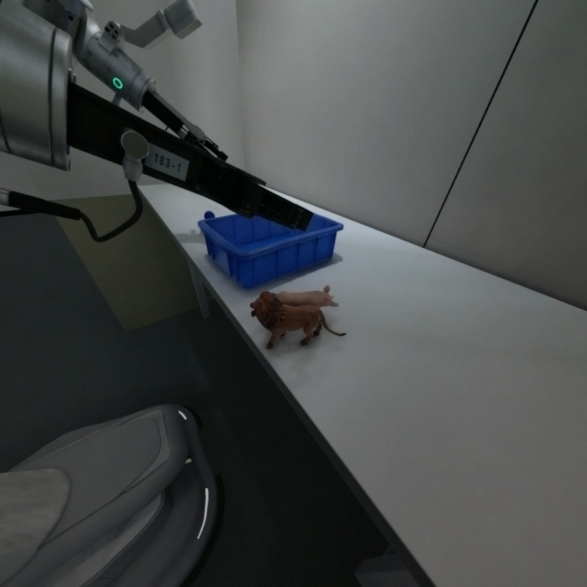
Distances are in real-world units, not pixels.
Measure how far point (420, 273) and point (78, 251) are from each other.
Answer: approx. 127.2 cm
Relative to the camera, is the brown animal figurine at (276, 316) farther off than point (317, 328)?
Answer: no
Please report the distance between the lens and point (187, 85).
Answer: approx. 84.5 cm
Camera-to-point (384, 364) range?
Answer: approx. 26.1 cm
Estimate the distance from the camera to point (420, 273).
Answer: approx. 44.3 cm
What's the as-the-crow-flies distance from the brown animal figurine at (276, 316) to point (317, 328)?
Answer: approx. 7.3 cm
